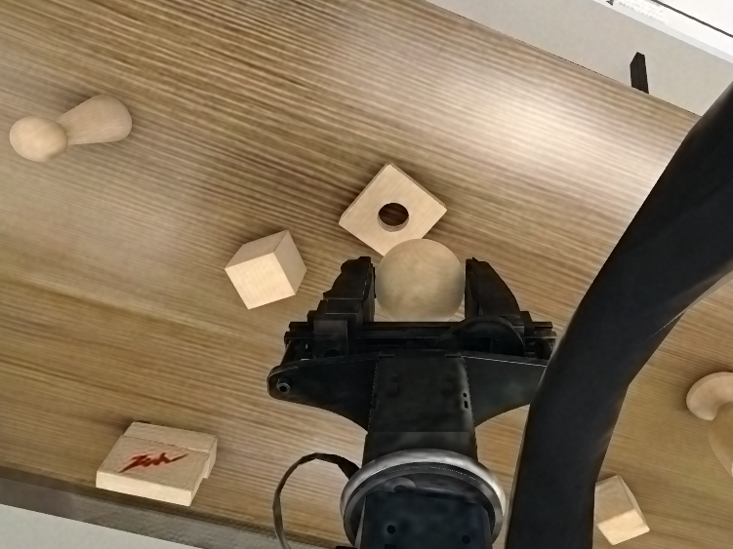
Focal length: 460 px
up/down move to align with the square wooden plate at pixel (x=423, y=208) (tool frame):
Up 0.5 inches.
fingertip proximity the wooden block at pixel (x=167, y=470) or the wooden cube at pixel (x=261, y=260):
The wooden cube.
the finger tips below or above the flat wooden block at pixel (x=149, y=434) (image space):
Above.
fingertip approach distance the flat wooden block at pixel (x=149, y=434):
2.2 inches.
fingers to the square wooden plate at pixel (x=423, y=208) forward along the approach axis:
2.3 inches.
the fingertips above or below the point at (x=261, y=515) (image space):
Above.
